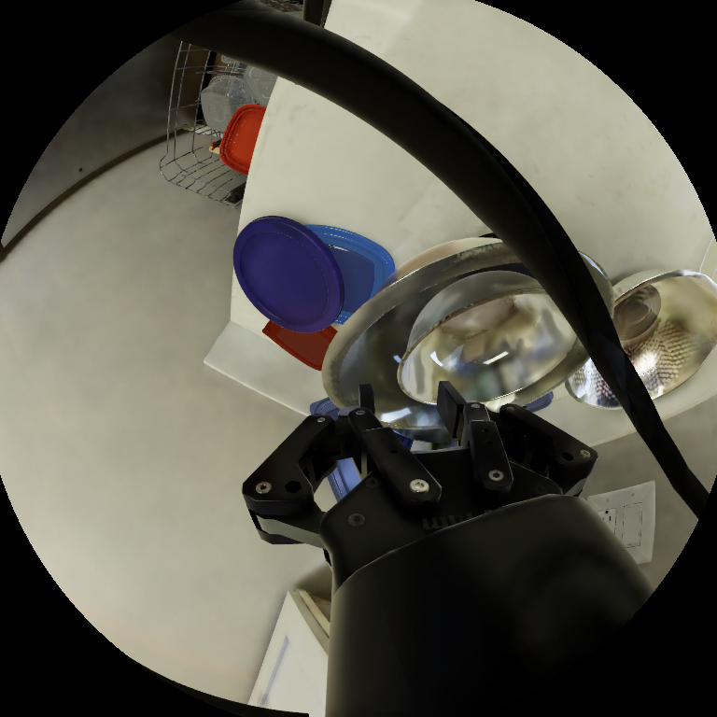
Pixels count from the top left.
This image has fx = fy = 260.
The spot at 147,312 is how far from the camera? (in centimeters) Digits only.
Answer:
43.9
Between the blue round lid at pixel 266,262 and the dish rack at pixel 237,196, which is nearer the lens?
Answer:
blue round lid
Does the camera see the spot at 215,286 at a greater distance than the spot at 292,145? Answer yes or no.
Answer:
Yes
From where this photo was taken, how far away is the spot at 564,209? (in centimeters) Digits only.
Answer:
16.9
Estimate the camera's range to the spot at 279,403. (in centimeters) Digits only.
Answer:
50.5
From where the camera stands, is the spot at 613,218 or the spot at 211,260 closer?
Answer:
spot at 613,218
Tell me how far it is between the blue round lid at pixel 266,262 and the spot at 279,403. (in centimeters) Digits only.
Answer:
28.9
